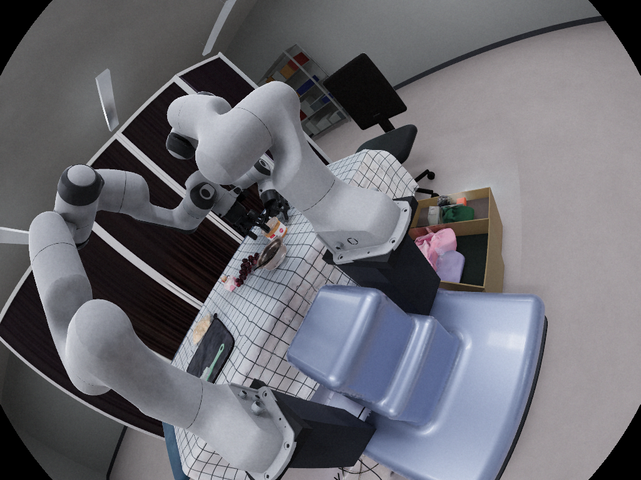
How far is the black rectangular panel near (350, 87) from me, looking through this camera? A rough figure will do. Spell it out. One hundred thirty-seven centimetres
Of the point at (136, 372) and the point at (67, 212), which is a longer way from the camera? The point at (67, 212)
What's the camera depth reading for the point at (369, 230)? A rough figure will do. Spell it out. Forty-six centimetres
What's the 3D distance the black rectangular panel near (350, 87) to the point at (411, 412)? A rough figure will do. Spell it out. One hundred sixty-five centimetres
